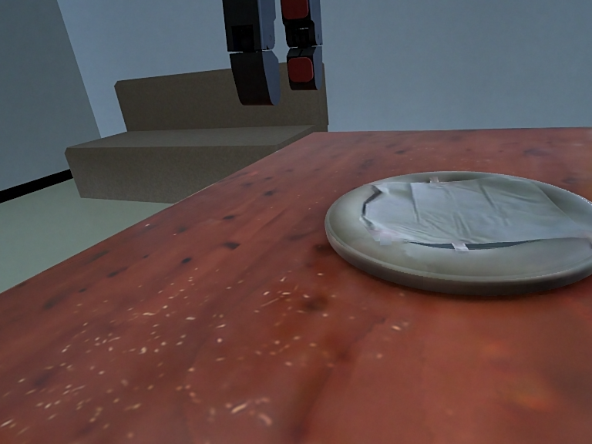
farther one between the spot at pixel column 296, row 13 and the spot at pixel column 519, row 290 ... spot at pixel column 296, row 13
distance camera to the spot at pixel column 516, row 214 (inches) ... 12.6
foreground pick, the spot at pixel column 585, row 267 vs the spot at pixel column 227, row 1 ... spot at pixel column 585, row 267
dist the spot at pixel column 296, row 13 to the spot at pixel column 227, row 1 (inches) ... 5.1
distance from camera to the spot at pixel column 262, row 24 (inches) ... 14.2
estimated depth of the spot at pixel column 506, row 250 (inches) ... 10.4
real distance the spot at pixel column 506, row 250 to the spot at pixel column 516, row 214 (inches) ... 2.9
